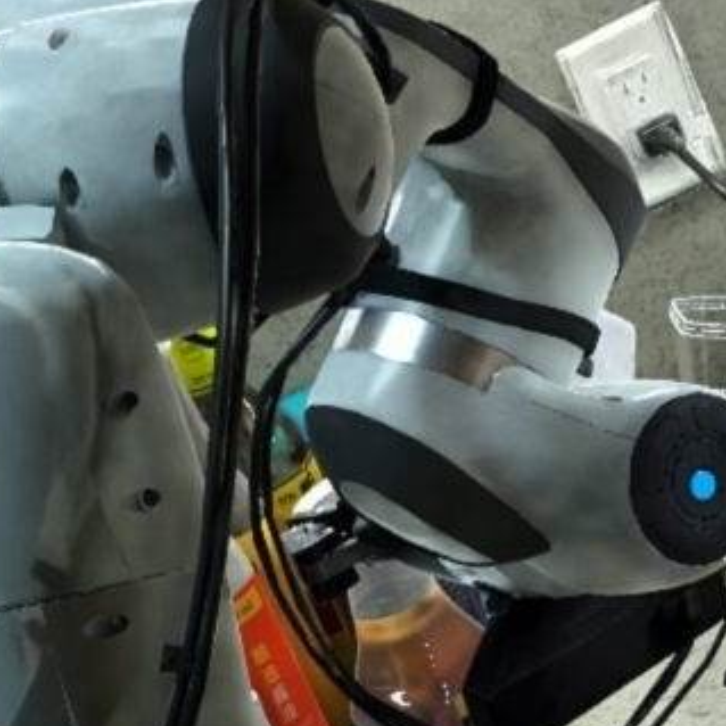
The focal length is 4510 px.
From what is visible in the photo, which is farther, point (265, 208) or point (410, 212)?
point (410, 212)

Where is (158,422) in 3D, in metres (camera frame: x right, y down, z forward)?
(-0.062, 0.018, 1.362)

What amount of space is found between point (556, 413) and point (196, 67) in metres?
0.42

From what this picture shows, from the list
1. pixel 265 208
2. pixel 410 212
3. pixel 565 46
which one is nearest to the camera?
pixel 265 208

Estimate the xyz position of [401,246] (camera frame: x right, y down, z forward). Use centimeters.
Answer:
(1.6, -4.6, 180.9)

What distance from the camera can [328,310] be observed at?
5.974ft

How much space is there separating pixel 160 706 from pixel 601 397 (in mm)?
481

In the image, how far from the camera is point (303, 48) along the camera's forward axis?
4.615 ft

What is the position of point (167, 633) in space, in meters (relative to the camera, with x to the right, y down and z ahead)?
(-0.058, 0.081, 1.347)

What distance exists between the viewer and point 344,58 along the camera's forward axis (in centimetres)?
142.2

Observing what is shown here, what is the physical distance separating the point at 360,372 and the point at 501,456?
2.59 inches

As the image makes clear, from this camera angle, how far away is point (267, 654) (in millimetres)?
2468

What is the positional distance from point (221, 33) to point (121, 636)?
0.19m

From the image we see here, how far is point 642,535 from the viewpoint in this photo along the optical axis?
1.78 metres

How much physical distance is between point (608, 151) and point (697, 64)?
0.91 meters

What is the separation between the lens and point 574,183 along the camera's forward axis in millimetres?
1803

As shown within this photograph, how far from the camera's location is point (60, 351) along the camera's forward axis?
1.34 meters

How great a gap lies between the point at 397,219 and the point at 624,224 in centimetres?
9.2

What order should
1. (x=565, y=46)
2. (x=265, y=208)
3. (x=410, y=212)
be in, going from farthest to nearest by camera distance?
(x=565, y=46), (x=410, y=212), (x=265, y=208)

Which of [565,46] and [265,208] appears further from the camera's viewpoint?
[565,46]

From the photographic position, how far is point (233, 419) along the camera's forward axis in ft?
4.32

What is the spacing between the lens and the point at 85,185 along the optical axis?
1.40m
